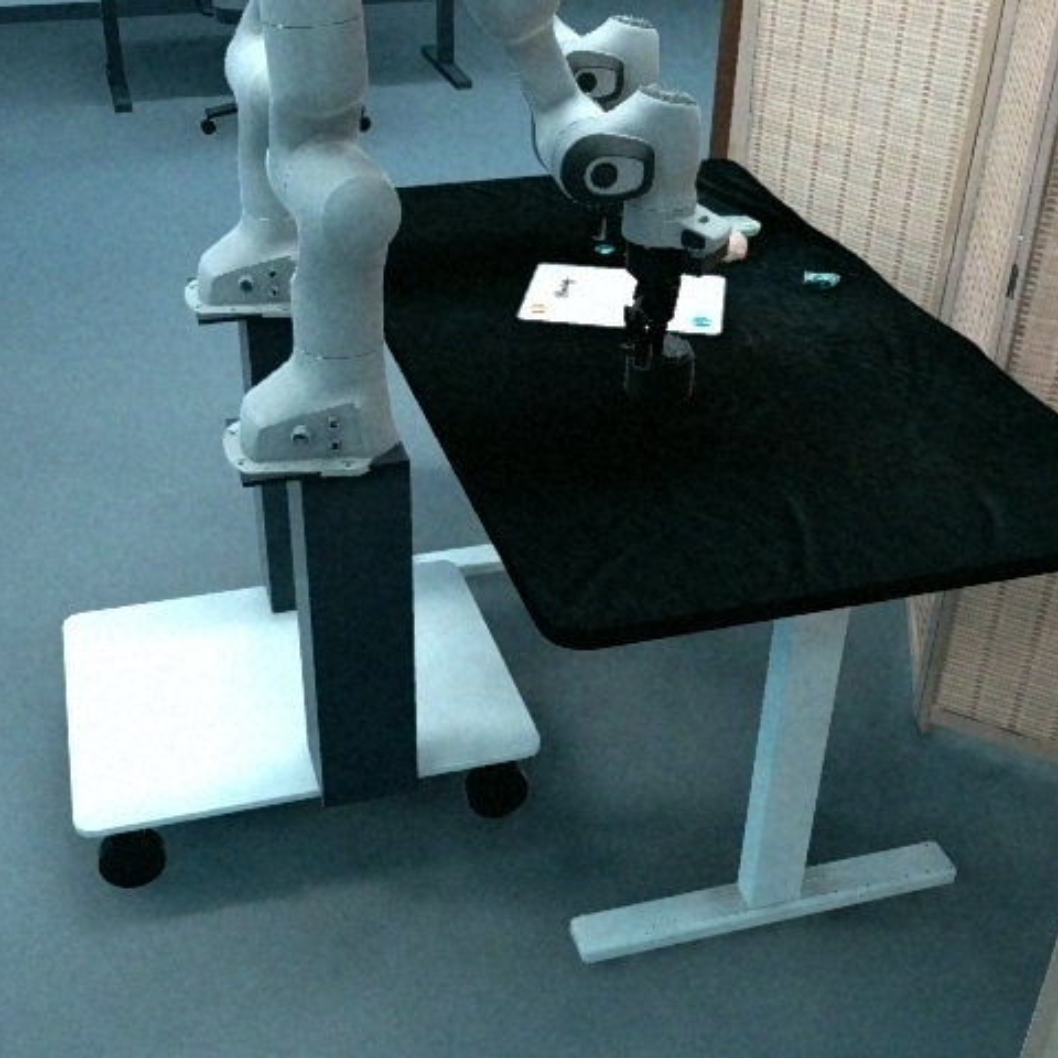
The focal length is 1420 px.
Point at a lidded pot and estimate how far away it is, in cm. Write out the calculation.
Pixel: (668, 389)
Endpoints: (625, 374), (691, 374)
Span in the image = 691 − 625 = 66 px
Real span ≈ 8.7 cm
Distance = focal length × real span ÷ span in the image = 1420 × 8.7 ÷ 66 = 187.2 cm
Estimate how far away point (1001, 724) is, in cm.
238.4
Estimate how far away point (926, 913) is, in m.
2.115
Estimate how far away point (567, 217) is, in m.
2.537
